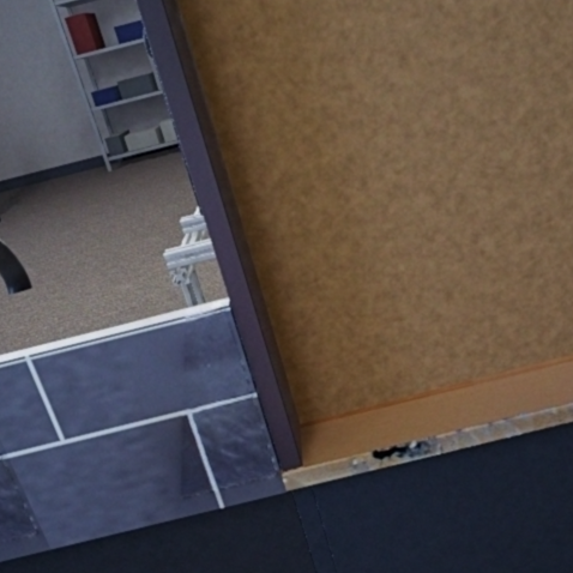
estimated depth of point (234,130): 32cm
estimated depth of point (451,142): 33cm
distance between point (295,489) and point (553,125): 23cm
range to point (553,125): 32cm
